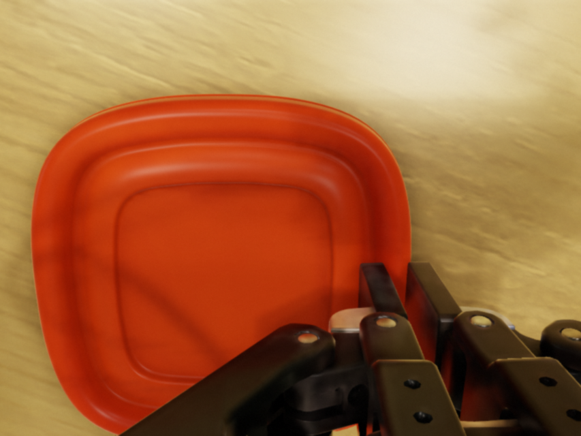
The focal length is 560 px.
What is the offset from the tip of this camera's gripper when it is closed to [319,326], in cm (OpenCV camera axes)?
(-2.2, 1.2, 0.6)

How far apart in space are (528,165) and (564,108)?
0.067ft

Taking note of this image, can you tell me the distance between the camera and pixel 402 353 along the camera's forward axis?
11.1 cm

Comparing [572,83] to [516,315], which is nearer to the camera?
[572,83]

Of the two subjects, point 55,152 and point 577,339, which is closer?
point 577,339

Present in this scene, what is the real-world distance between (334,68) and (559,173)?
81 millimetres

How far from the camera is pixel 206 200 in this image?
164 millimetres

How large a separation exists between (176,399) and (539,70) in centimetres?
14.1

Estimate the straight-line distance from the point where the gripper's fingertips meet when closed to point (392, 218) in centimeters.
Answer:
2.5

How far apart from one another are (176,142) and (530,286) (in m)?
0.13

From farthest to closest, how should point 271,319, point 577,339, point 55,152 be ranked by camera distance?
point 271,319 → point 55,152 → point 577,339

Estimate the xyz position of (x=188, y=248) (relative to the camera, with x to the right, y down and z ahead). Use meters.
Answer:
(-0.031, 0.009, 0.168)

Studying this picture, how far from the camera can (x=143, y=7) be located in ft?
0.53

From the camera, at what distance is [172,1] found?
6.29 inches

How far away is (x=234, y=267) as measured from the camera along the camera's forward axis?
0.558ft

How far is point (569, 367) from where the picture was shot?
11.7cm

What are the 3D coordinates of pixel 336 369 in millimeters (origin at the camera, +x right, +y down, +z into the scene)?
(10, 32, 117)

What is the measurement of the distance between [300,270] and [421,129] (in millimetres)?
58

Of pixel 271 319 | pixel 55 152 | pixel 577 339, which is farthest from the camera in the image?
pixel 271 319

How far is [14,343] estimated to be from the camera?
0.630 feet

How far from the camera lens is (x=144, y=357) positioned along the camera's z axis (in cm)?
17.8

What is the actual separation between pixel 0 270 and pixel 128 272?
0.157 ft

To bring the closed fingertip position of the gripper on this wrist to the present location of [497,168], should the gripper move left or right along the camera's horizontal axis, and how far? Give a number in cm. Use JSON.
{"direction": "right", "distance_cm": 3.5}

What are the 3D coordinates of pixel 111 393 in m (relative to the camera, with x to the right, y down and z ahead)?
(-0.058, 0.057, 0.182)

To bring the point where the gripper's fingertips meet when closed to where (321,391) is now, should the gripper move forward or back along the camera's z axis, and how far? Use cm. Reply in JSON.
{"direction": "back", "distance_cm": 5.4}

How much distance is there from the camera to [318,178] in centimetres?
16.0

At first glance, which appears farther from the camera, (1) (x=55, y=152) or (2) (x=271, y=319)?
(2) (x=271, y=319)
